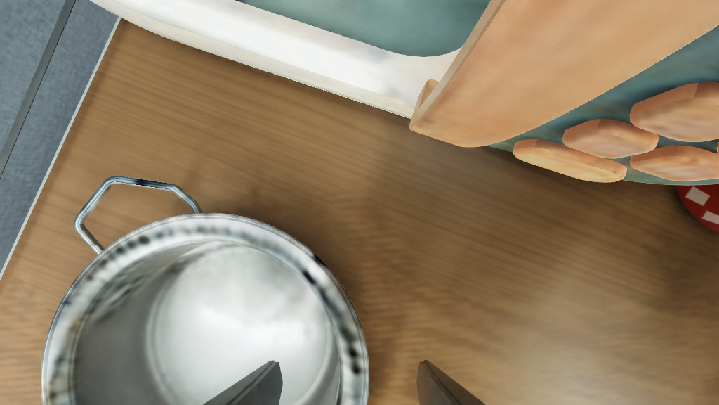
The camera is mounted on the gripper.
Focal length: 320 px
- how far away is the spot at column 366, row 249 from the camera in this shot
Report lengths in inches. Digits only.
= 5.1
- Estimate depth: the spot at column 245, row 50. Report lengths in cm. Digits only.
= 10.9
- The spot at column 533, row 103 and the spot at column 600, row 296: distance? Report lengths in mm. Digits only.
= 120
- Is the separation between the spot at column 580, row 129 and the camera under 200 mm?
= Yes
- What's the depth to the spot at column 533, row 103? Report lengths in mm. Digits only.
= 47
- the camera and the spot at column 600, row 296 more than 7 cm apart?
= Yes
